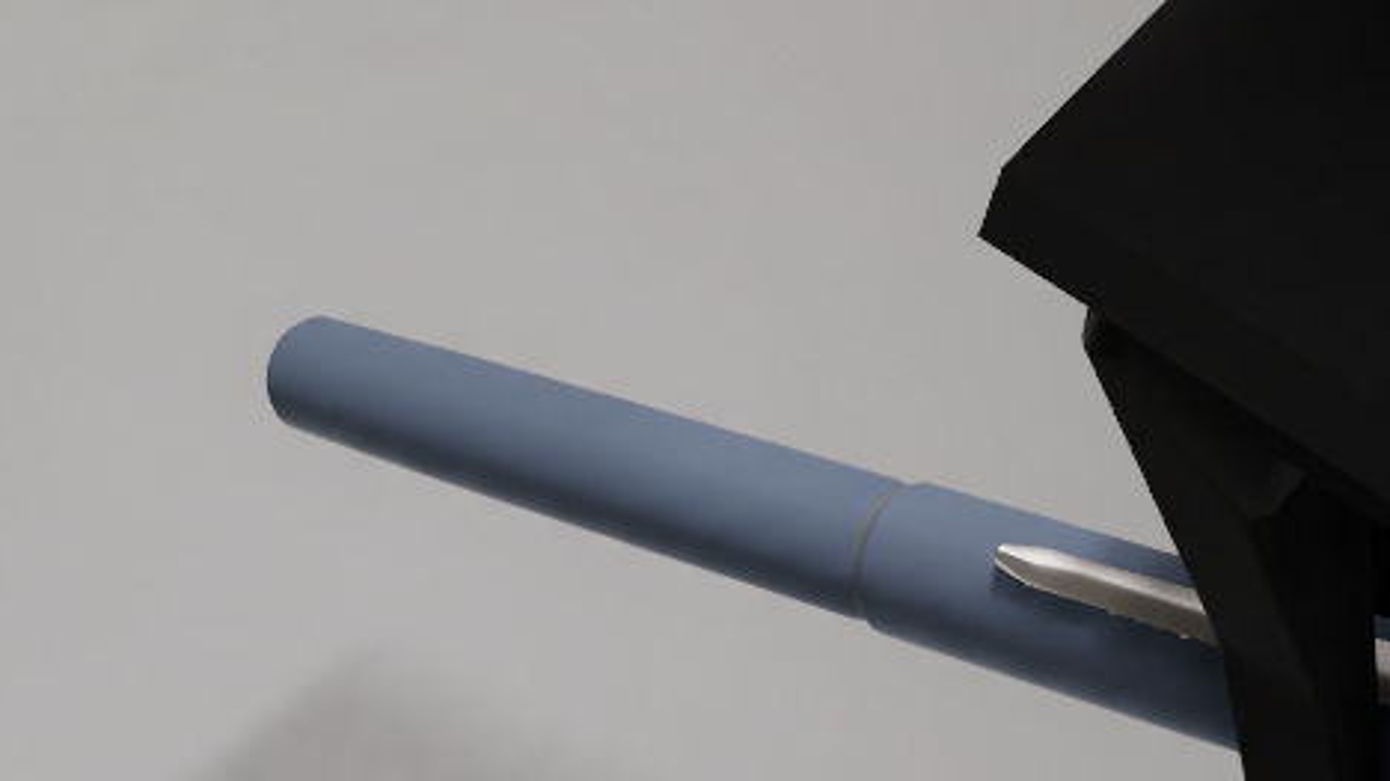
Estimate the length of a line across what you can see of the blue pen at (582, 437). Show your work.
Physical size ≈ 1.3 cm
Edges: (556, 519), (598, 392)
Apparent size = √((598 − 556)² + (519 − 392)²) = 134 px
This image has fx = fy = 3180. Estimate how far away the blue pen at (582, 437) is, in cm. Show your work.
Distance = focal length × physical size ÷ apparent size = 3180 × 1.3 ÷ 134 = 30.9 cm
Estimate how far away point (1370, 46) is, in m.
0.18
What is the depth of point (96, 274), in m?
0.44
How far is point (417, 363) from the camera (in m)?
0.32
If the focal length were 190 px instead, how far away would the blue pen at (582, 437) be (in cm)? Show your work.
Distance = focal length × physical size ÷ apparent size = 190 × 1.3 ÷ 134 = 1.8 cm
